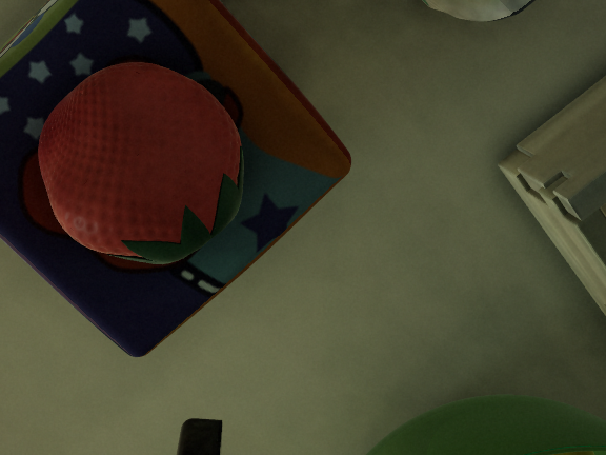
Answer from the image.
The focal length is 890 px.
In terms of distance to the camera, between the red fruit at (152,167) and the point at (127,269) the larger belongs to the point at (127,269).
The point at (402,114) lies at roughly 307mm from the camera.
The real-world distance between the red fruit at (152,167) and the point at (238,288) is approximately 138mm.
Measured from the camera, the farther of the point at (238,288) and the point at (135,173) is the point at (238,288).
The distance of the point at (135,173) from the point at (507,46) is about 170mm.
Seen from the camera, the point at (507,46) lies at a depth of 306mm.
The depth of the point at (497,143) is 317mm.
